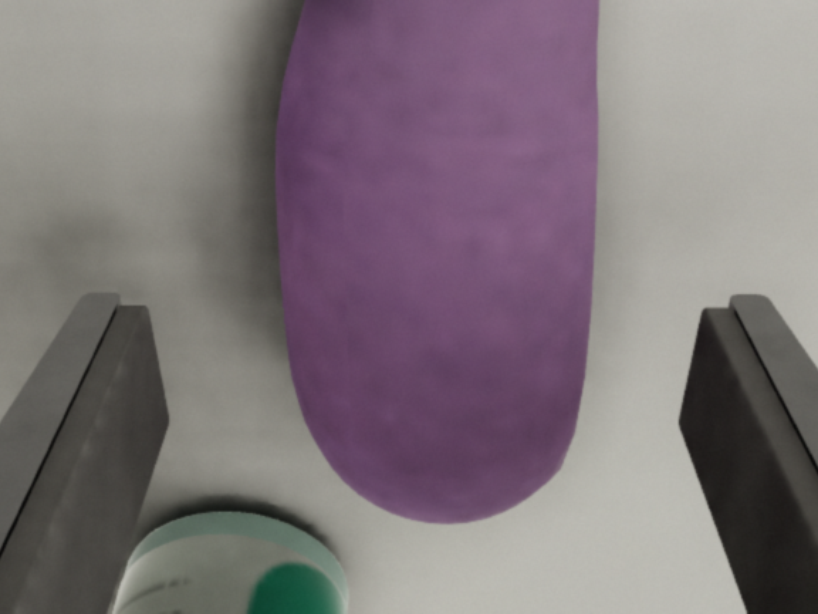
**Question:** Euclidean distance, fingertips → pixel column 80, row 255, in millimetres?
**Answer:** Approximately 62 mm.

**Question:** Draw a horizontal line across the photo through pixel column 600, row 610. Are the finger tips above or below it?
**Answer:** Above.

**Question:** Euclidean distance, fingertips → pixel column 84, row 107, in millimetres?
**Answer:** Approximately 60 mm.

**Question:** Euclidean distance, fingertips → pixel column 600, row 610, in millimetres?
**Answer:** Approximately 102 mm.

